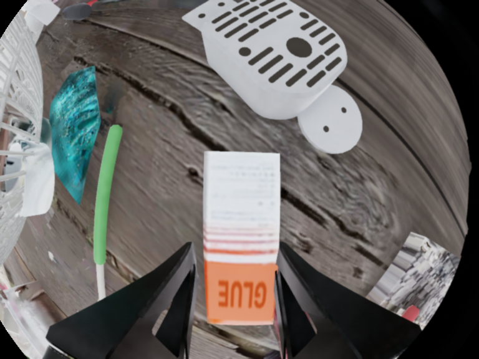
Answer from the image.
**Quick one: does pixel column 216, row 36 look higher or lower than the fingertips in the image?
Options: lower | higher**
higher

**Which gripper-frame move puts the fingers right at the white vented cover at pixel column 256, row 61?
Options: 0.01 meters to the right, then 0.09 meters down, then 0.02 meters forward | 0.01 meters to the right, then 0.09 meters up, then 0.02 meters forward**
0.01 meters to the right, then 0.09 meters up, then 0.02 meters forward

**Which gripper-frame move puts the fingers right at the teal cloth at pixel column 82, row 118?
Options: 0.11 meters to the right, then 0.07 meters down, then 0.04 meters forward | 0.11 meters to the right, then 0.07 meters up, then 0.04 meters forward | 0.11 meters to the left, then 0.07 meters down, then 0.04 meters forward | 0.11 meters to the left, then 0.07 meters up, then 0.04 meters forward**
0.11 meters to the left, then 0.07 meters up, then 0.04 meters forward

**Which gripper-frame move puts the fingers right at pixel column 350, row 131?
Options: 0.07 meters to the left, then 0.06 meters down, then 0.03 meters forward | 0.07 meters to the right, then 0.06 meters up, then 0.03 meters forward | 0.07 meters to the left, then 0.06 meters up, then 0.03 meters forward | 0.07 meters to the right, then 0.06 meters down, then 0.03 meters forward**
0.07 meters to the right, then 0.06 meters up, then 0.03 meters forward

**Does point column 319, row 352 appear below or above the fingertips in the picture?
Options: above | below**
below

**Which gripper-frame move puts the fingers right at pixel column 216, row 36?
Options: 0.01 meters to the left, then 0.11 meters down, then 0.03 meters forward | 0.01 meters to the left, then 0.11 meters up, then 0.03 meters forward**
0.01 meters to the left, then 0.11 meters up, then 0.03 meters forward

